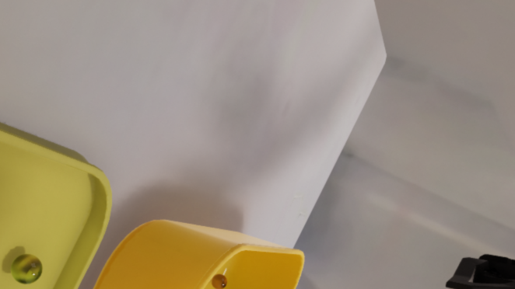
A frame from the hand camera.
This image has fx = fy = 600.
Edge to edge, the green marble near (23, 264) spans 1.3 centimeters.
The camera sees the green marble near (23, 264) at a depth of 25.3 centimeters.
